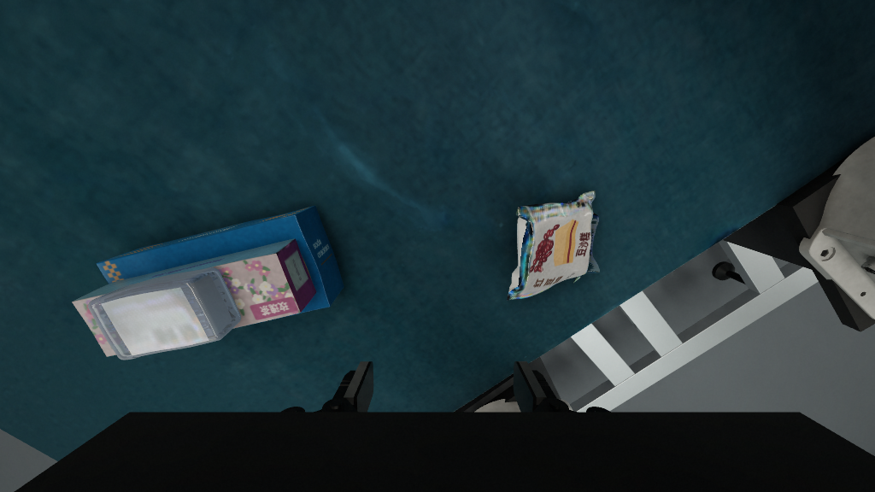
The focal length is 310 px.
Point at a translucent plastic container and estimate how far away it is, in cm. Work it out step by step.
Position in the image: (159, 318)
Opposite edges: (156, 277), (173, 350)
Apparent size = √((173 − 156)² + (350 − 277)²) = 75 px
True size ≈ 5.9 cm
Distance = focal length × true size / apparent size = 310 × 5.9 / 75 = 24.4 cm
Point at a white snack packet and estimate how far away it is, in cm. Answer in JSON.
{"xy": [546, 239], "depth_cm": 30.1}
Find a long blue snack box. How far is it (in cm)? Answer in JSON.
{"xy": [267, 228], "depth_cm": 29.1}
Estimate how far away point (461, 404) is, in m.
0.418
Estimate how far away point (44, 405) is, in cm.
41.4
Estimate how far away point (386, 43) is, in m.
0.286
